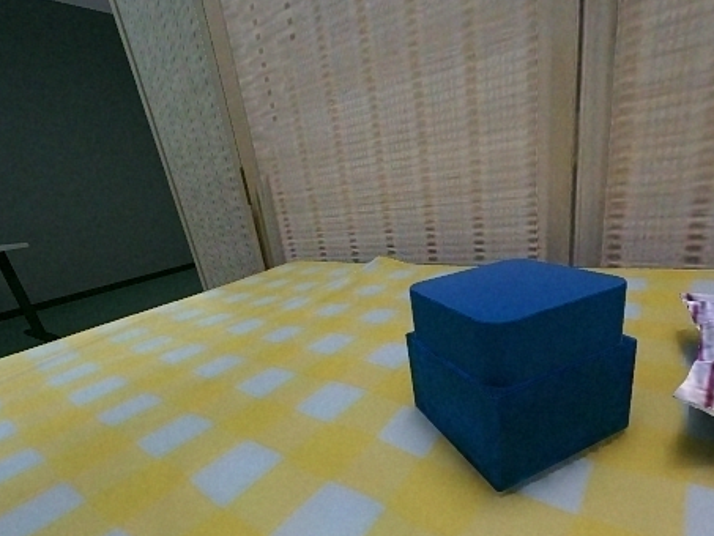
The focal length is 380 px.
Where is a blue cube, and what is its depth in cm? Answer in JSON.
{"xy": [500, 380], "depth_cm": 11.3}
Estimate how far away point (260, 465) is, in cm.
15.5
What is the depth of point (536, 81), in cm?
37.6
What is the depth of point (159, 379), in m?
0.248
